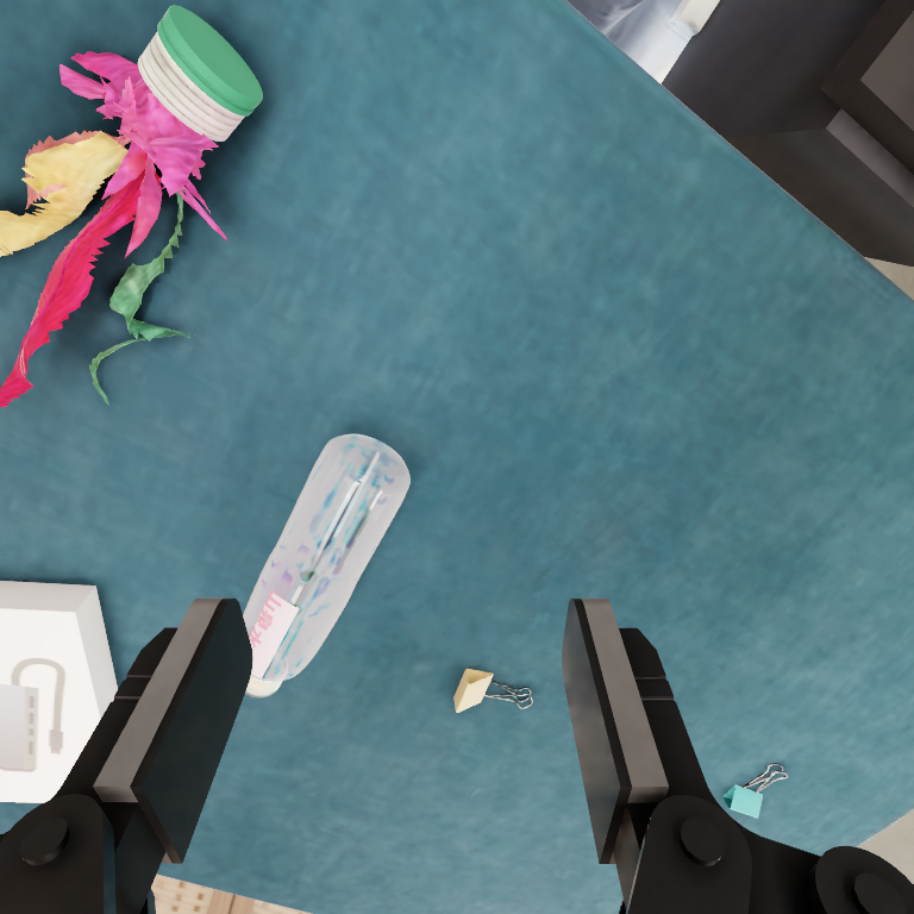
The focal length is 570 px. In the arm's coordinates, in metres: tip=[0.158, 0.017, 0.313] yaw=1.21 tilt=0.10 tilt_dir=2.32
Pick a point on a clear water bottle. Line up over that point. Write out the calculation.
Clear water bottle: at (349, 524)
Going straight down, the gripper lands at: (419, 338)
Error right in the picture ≈ -0.037 m
Error up in the picture ≈ -0.082 m
Picture right, in the arm's axes = (cos(yaw), sin(yaw)) = (cos(1.21), sin(1.21)) = (0.353, 0.936)
Picture up, in the arm's axes = (-sin(yaw), cos(yaw)) = (-0.936, 0.353)
Move = error right × picture right + error up × picture up = -0.037 × (0.353, 0.936) + (-0.082) × (-0.936, 0.353) = (0.064, -0.064) m
Target = tip + move = (0.158, 0.017) + (0.064, -0.064) = (0.222, -0.047) m
Length of the move = √(0.064² + (-0.064)²) = 0.091 m
Lined up already (within 0.02 m)? 0.091 ≥ 0.02, so no
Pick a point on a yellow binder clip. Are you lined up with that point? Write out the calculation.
Yellow binder clip: at (475, 681)
Going straight down, the gripper lands at: (419, 338)
Error right in the picture ≈ 0.035 m
Error up in the picture ≈ -0.258 m
Picture right, in the arm's axes = (cos(yaw), sin(yaw)) = (cos(1.21), sin(1.21)) = (0.353, 0.936)
Picture up, in the arm's axes = (-sin(yaw), cos(yaw)) = (-0.936, 0.353)
Move = error right × picture right + error up × picture up = 0.035 × (0.353, 0.936) + (-0.258) × (-0.936, 0.353) = (0.254, -0.058) m
Target = tip + move = (0.158, 0.017) + (0.254, -0.058) = (0.412, -0.041) m
Length of the move = √(0.254² + (-0.058)²) = 0.261 m
Lined up (within 0.02 m)? 0.261 ≥ 0.02, so no
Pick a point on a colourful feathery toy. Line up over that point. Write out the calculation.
Colourful feathery toy: at (171, 73)
Going straight down, the gripper lands at: (419, 338)
Error right in the picture ≈ -0.090 m
Error up in the picture ≈ 0.114 m
Picture right, in the arm's axes = (cos(yaw), sin(yaw)) = (cos(1.21), sin(1.21)) = (0.353, 0.936)
Picture up, in the arm's axes = (-sin(yaw), cos(yaw)) = (-0.936, 0.353)
Move = error right × picture right + error up × picture up = -0.090 × (0.353, 0.936) + 0.114 × (-0.936, 0.353) = (-0.138, -0.044) m
Target = tip + move = (0.158, 0.017) + (-0.138, -0.044) = (0.020, -0.027) m
Length of the move = √((-0.138)² + (-0.044)²) = 0.145 m
Lined up already (within 0.02 m)? 0.145 ≥ 0.02, so no
